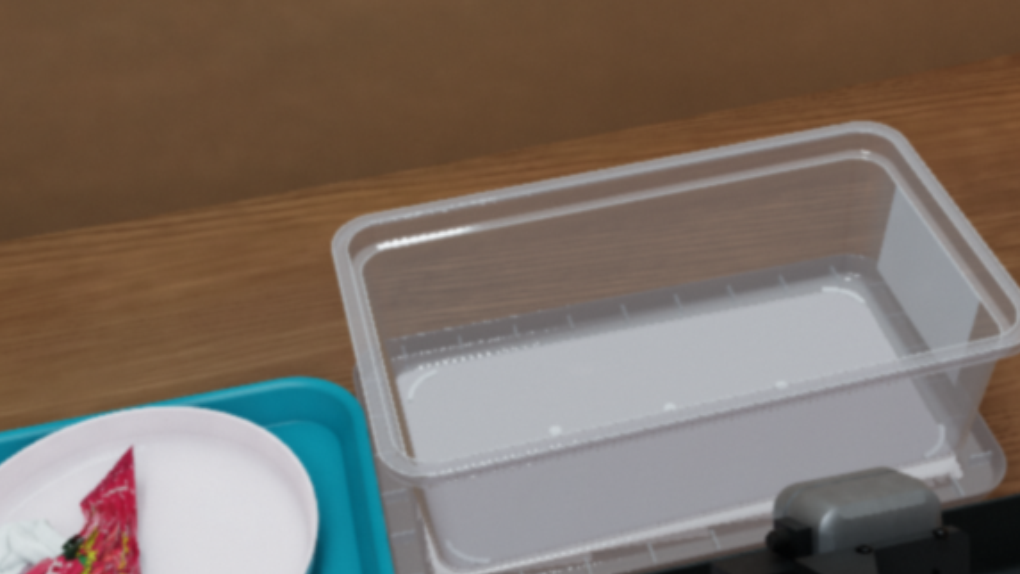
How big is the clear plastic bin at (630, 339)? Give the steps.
True size ≈ 31.6 cm
Edge pixels: (365, 405), (1000, 262)
Size in pixels = √((1000 − 365)² + (405 − 262)²) = 651 px
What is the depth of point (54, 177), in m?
0.955
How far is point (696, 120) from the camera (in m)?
1.054
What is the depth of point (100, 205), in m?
0.975
